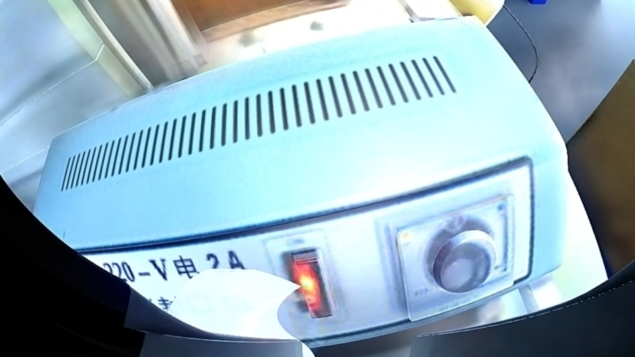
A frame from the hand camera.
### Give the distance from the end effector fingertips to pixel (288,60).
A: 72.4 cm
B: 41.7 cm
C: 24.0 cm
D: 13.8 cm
D

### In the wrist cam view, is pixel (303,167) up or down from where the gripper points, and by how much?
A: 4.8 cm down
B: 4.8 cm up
B

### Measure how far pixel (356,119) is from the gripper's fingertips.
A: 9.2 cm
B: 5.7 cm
A

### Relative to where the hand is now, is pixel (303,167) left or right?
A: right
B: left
B

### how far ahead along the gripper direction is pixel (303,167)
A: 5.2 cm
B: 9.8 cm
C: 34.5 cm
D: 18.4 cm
A

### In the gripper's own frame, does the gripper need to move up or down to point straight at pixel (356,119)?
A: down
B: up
B

